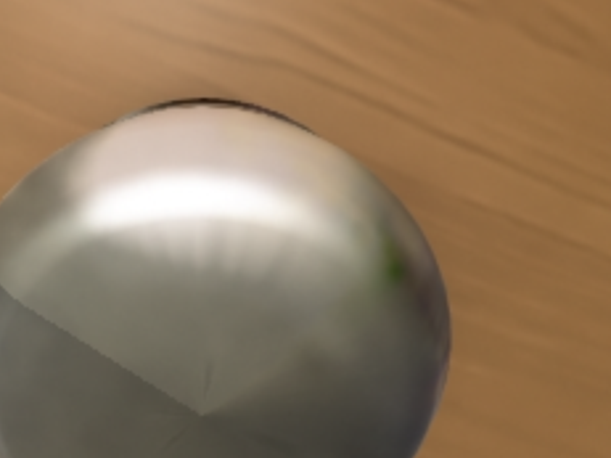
From the camera's point of view, is the surface at 152,25 more than 200 mm away? True or false? false
Depth estimate for the round metal container at 265,342, please. Give it in millimeters. The round metal container at 265,342 sits about 74 mm away.
What is the distance between the surface at 562,326 and the round metal container at 265,342, measured point to point (millimeters)? My estimate is 135 mm.
What's the distance to the surface at 506,252 from the camera position (millimeters)? I'd estimate 155 mm.
What's the depth of the surface at 366,189 in this frame (millimeters)? 80 mm from the camera.
Can you tell how far the surface at 532,35 is from the camera (millimeters)? 135 mm or so.
